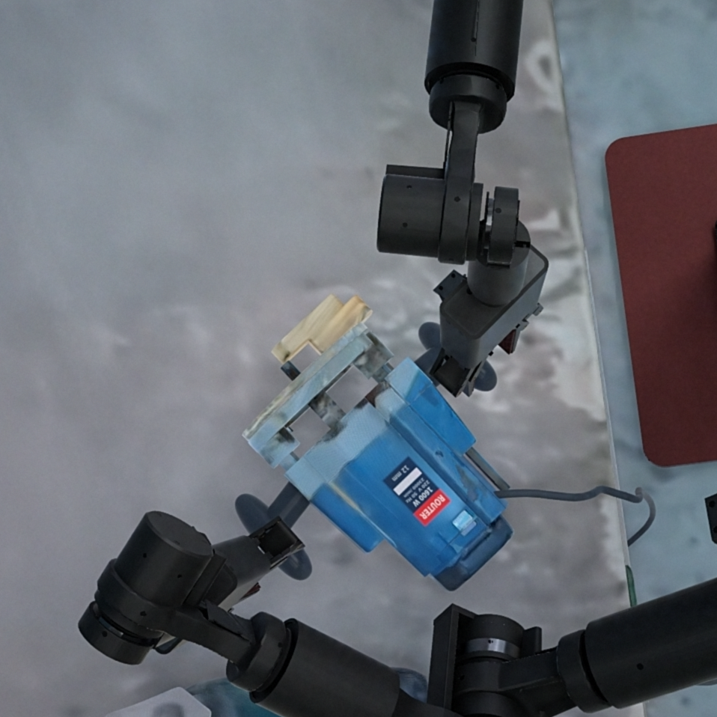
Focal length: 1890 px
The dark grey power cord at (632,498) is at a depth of 186 cm.
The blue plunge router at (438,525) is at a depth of 179 cm.
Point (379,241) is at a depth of 141 cm.
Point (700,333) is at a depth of 260 cm.
